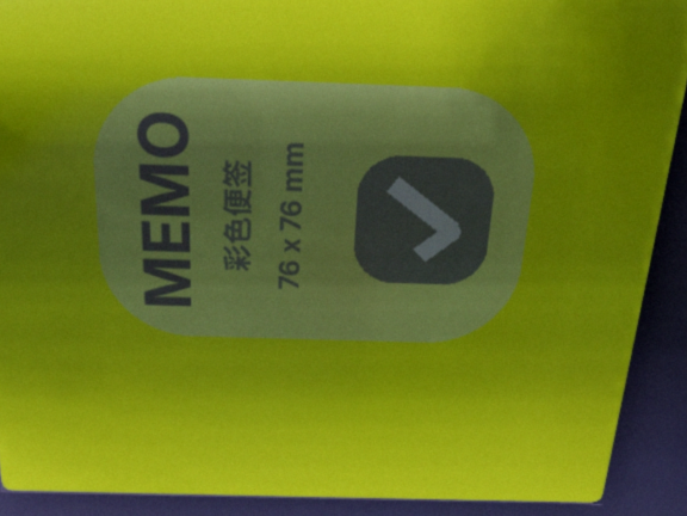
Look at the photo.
Depth estimate for pixel (x=228, y=378), please. Round it.
Answer: about 11 cm
In this image, is pixel (x=446, y=243) over 4 cm away from the camera? Write 1 for yes and 0 for no.
Answer: 1
If I'm looking through this camera, how far away is pixel (x=190, y=96)? Round it.
Answer: about 10 cm
distance from camera to pixel (x=427, y=346)? Round it.
Answer: about 11 cm
